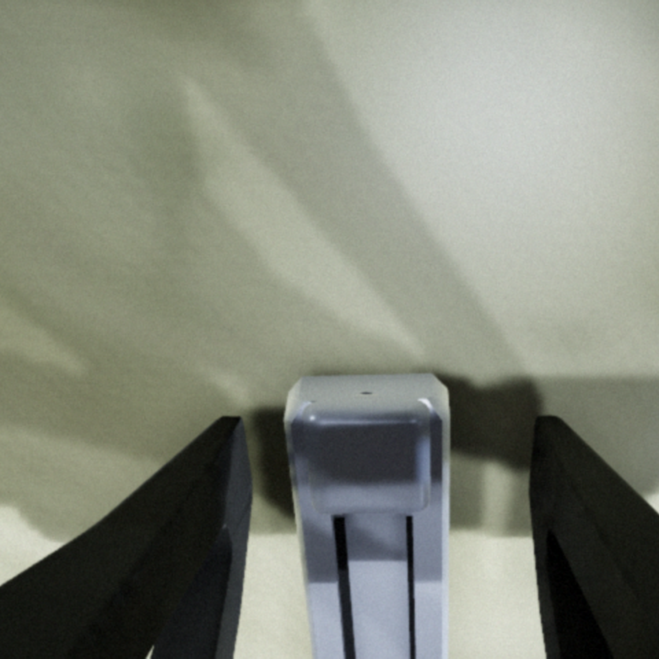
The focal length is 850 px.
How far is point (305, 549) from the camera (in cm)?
11.8
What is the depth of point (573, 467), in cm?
9.4
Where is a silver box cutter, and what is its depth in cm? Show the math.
Position in the image: (385, 593)
Opposite edges: (295, 516), (448, 516)
Apparent size = 448 - 295 = 153 px
Physical size ≈ 2.1 cm
Depth = focal length × physical size / apparent size = 850 × 2.1 / 153 = 11.7 cm
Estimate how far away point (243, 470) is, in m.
0.114
